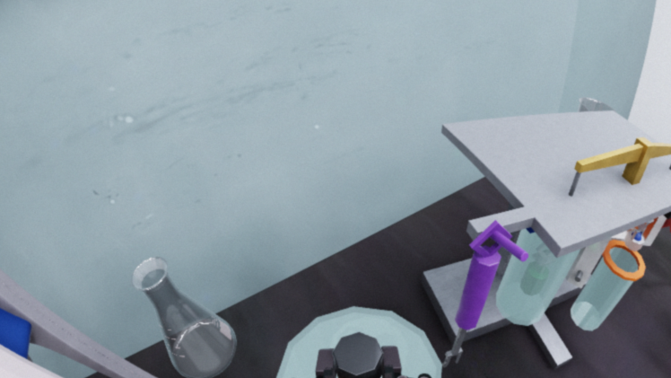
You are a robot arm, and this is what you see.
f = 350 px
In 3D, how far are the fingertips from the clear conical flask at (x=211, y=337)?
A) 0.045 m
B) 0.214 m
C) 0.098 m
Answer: B
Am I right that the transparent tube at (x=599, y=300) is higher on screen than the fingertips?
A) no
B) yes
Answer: B
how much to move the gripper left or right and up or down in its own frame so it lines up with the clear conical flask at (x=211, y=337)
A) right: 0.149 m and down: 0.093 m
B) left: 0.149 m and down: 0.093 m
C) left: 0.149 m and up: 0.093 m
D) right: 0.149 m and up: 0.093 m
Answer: B
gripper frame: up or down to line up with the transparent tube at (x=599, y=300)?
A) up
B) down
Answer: B
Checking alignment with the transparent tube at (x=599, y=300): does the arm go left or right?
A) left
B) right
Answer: B
